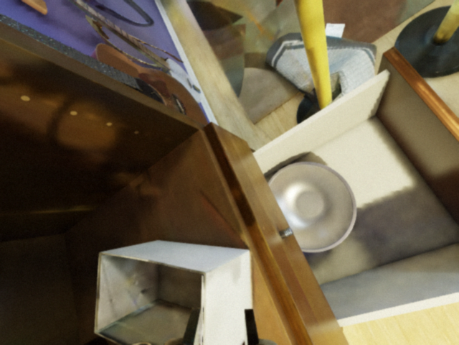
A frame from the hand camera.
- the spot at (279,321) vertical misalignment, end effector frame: 3.3 cm down.
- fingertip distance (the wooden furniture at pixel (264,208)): 15.5 cm.
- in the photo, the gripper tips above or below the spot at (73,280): Below.
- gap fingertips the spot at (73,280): 38.0 cm.
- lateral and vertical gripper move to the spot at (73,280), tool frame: 28.6 cm to the left / 7.3 cm down.
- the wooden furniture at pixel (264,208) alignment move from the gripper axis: 5.3 cm to the right / 7.2 cm up.
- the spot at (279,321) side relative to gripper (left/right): Right.
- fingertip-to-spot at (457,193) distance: 41.7 cm.
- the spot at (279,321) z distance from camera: 21.4 cm.
